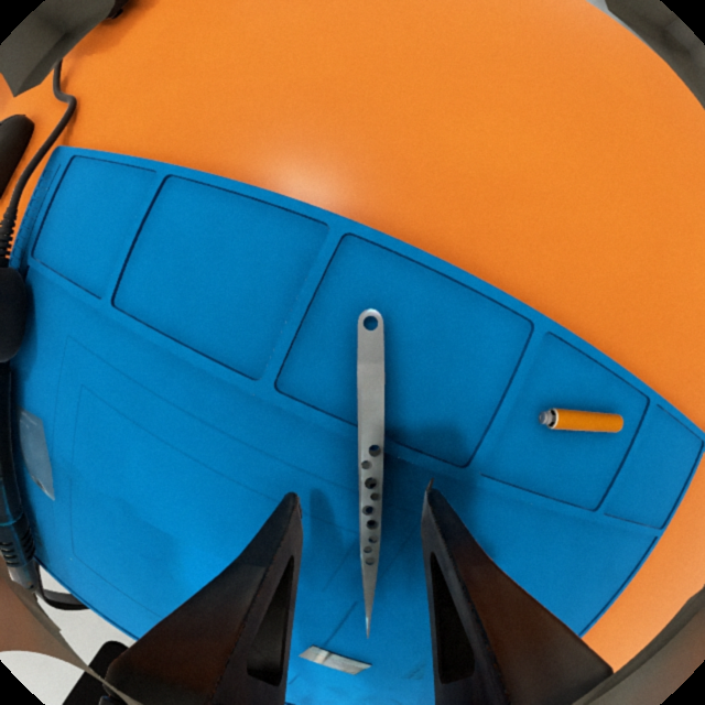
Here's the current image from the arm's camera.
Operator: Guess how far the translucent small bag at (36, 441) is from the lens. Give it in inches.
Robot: approx. 4.6 inches
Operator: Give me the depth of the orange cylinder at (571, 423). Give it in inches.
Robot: approx. 4.1 inches
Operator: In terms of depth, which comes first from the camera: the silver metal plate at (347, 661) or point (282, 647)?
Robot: point (282, 647)
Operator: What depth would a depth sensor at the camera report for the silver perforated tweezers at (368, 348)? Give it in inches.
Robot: approx. 4.2 inches
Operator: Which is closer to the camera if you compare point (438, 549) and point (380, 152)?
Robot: point (438, 549)
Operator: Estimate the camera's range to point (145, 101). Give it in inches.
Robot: approx. 4.3 inches
